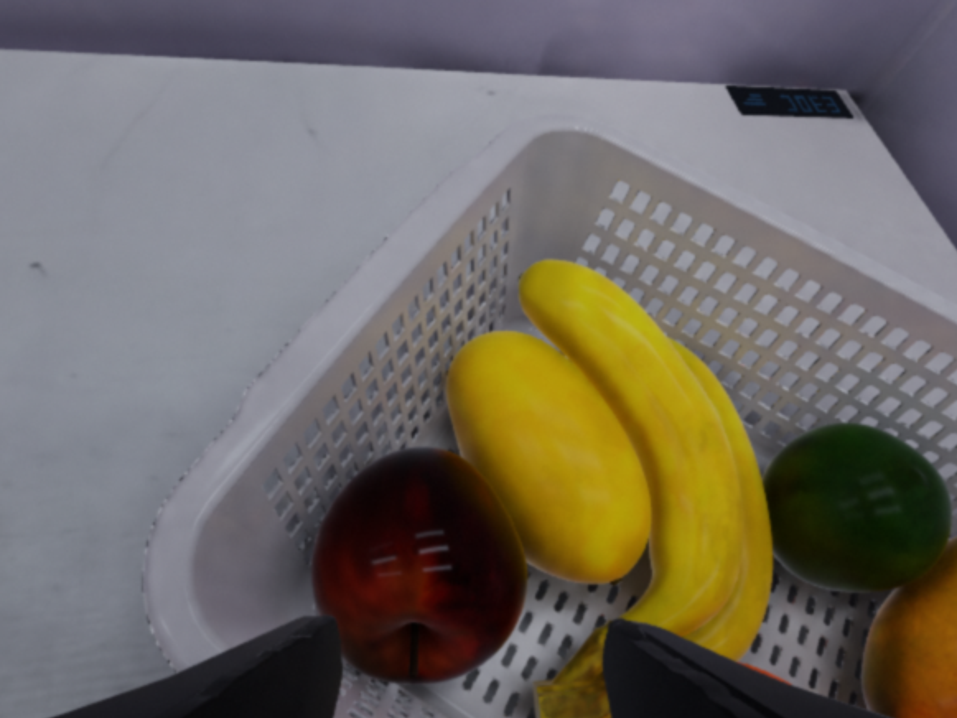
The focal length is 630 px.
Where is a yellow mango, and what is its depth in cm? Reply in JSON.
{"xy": [511, 377], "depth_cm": 25.2}
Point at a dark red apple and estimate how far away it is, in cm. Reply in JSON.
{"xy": [404, 539], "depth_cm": 19.8}
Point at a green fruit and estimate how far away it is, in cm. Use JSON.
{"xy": [878, 536], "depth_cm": 25.2}
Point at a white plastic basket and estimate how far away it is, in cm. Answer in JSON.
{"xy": [216, 557], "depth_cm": 17.6}
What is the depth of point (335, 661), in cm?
9.8
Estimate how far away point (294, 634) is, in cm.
8.4
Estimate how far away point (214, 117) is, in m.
0.388
